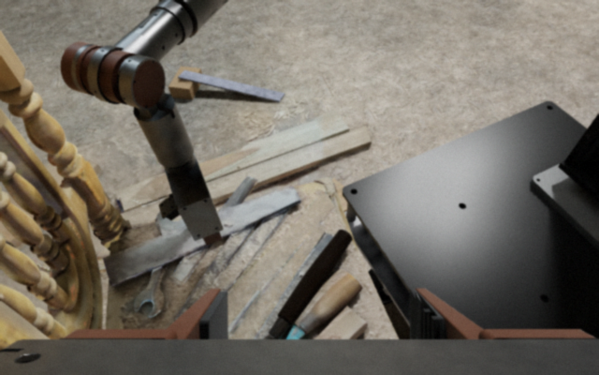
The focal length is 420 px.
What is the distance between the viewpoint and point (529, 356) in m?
0.09

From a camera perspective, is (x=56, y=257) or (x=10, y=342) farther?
(x=56, y=257)

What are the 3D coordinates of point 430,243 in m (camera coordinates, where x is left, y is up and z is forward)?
(-0.223, -0.095, 0.719)

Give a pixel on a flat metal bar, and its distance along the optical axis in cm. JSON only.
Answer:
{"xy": [268, 227], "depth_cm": 72.3}

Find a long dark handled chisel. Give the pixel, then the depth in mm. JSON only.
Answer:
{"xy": [342, 239], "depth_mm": 666}

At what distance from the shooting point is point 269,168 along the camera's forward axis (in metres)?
1.31

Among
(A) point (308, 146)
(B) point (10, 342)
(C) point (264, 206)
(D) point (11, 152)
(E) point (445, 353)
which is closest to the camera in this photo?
(E) point (445, 353)

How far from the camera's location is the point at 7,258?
1.313 ft

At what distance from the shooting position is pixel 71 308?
1.694ft

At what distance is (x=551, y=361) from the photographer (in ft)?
0.27

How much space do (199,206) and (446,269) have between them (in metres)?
0.41

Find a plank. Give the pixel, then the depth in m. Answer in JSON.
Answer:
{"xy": [281, 147], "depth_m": 1.348}

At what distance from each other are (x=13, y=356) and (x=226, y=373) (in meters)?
0.04

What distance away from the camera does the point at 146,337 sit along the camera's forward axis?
0.339 feet

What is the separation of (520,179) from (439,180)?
151 mm

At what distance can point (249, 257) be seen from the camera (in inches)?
27.22

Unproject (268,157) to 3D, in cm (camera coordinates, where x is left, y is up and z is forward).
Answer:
(9.8, 9.2, 132.5)

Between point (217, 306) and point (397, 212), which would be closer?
point (217, 306)

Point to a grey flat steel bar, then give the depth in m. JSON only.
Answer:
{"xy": [128, 261], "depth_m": 0.694}

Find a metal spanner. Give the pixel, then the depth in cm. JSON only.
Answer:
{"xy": [154, 286], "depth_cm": 67.2}

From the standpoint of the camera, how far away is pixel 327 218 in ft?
2.40

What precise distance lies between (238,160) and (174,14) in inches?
32.03
